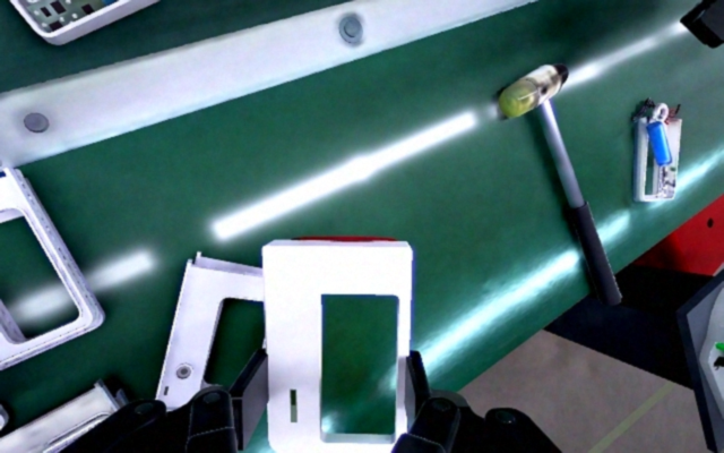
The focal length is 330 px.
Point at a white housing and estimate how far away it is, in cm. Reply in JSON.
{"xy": [287, 261], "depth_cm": 13.8}
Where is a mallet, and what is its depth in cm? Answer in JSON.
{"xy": [511, 105], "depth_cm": 30.0}
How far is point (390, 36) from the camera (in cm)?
27.3
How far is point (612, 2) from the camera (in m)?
0.366
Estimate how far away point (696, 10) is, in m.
0.235
